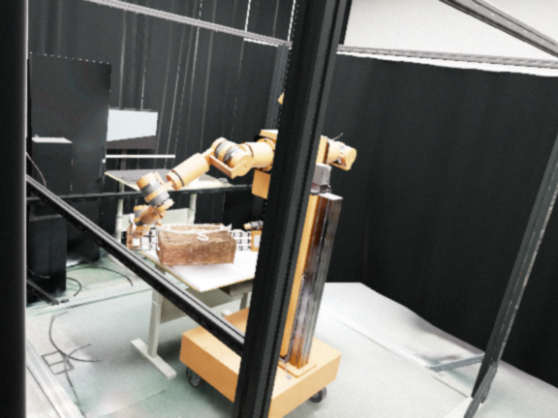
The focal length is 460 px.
how far the brown woven basket @ (170, 242) from the spot at pixel (228, 208)
Report lengths in meters. Leave out the unit. 1.84
Please tell me the depth of the brown woven basket @ (170, 242) as seen from the camera. Report lengths in meters. Leave out the unit. 2.20
Need the camera-distance difference: the spot at pixel (249, 197) minus the spot at pixel (244, 377). Report lengths in meters. Leave out the unit. 2.91
Guess how far the spot at pixel (375, 48) is from the lens. Report lengths in meters. Leave out the unit. 3.03
Which one is less deep in the scene, the spot at pixel (1, 227) or the spot at pixel (294, 242)? spot at pixel (294, 242)
